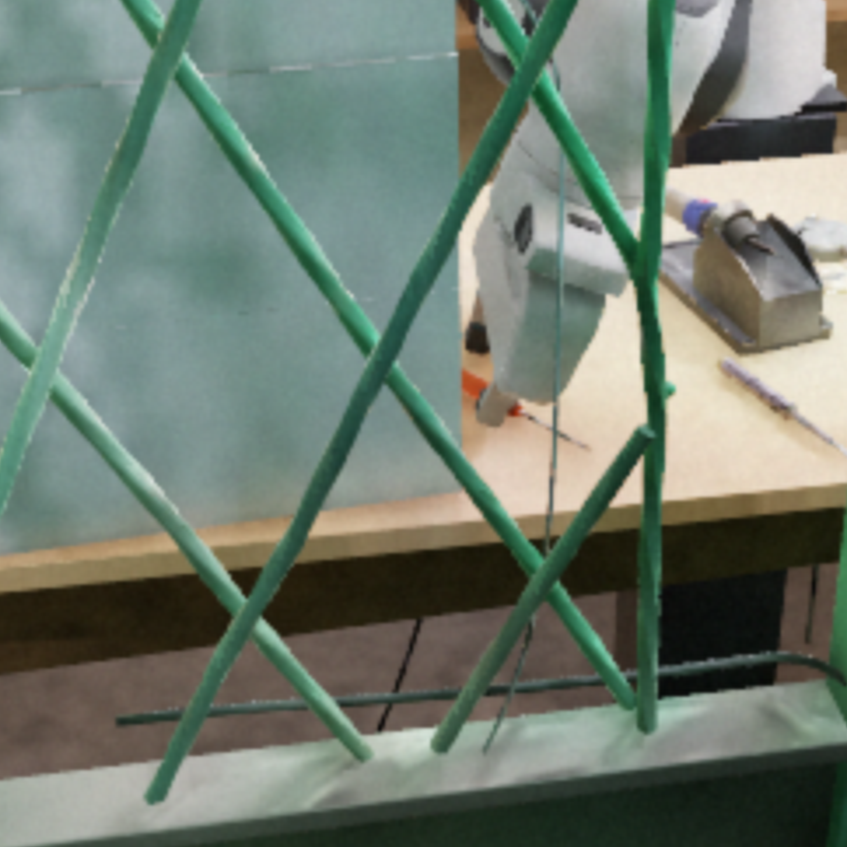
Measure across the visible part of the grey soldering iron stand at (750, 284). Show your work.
Actual span ≈ 8.8 cm
Edge pixels: (710, 328), (797, 234)
Span in pixels = √((797 − 710)² + (328 − 234)²) = 128 px
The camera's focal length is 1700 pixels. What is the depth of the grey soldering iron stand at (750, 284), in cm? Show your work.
Depth = focal length × actual span ÷ span in pixels = 1700 × 8.8 ÷ 128 = 116.9 cm
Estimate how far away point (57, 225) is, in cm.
86.4
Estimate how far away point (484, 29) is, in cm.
106.2
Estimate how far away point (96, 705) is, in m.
2.00
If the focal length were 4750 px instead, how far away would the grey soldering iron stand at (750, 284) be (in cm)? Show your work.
Depth = focal length × actual span ÷ span in pixels = 4750 × 8.8 ÷ 128 = 326.6 cm
